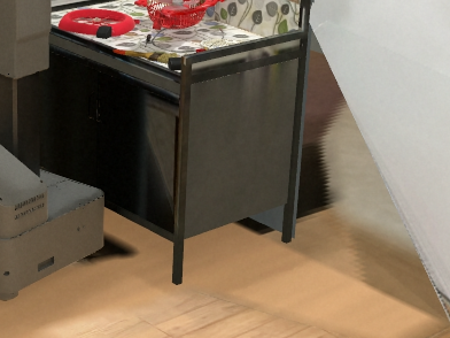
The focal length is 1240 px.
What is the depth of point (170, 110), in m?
3.819
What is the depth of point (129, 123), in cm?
398.9
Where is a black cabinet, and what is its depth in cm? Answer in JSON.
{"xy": [144, 161], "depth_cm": 397.7}
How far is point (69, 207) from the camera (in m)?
3.939
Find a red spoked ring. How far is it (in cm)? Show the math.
Pixel: (129, 24)
Edges: (62, 18), (134, 28)
Size in pixels = √((134 − 62)² + (28 − 18)²) = 73 px
Actual size ≈ 24.3 cm
Depth = focal length × actual size / size in pixels = 1240 × 24.3 / 73 = 412.8 cm
